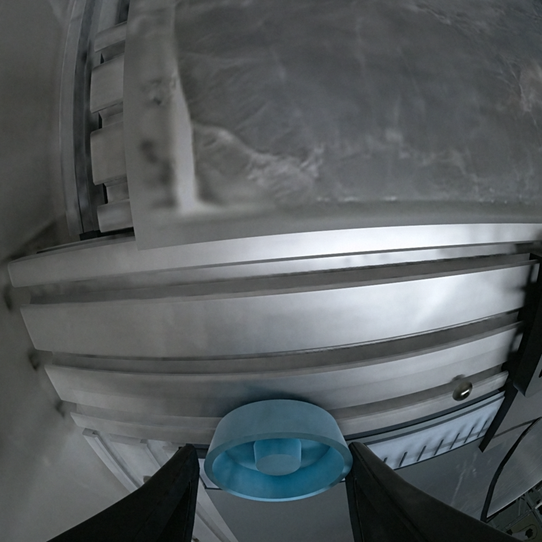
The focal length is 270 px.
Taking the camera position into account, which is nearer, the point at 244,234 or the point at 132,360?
the point at 244,234

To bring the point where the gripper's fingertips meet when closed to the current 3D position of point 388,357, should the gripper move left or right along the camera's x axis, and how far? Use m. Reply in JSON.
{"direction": "right", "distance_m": 0.041}

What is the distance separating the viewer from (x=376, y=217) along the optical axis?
69mm

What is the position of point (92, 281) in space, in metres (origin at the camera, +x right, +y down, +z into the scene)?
(-0.066, 0.004, 0.083)

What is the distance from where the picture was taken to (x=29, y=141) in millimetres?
81

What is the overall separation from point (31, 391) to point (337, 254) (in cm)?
14.1

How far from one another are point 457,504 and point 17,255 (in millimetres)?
380

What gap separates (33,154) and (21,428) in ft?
0.42

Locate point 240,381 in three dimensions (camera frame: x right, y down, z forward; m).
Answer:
(-0.010, 0.037, 0.084)

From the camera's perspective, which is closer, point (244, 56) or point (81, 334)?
point (244, 56)

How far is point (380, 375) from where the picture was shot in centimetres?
8.5

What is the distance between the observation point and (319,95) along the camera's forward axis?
0.06 m

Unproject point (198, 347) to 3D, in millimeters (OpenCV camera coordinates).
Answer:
(-23, 24, 80)

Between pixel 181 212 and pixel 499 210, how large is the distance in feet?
0.35

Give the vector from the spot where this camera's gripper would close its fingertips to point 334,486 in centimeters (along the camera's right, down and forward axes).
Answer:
(3.2, 3.8, 2.0)

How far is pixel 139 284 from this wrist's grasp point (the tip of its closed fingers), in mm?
81

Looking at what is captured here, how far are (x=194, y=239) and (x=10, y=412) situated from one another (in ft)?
0.37

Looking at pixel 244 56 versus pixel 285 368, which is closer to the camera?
pixel 244 56

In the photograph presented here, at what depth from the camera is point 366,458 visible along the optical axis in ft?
0.22

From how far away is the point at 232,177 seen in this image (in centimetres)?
6.5

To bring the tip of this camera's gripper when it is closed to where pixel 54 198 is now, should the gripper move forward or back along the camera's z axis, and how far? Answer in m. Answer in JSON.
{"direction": "forward", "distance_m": 0.024}

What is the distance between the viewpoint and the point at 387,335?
8.0cm

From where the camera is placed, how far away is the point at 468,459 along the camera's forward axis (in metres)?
0.11

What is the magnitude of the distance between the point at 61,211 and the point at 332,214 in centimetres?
14.0

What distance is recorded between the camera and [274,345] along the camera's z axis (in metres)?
0.08
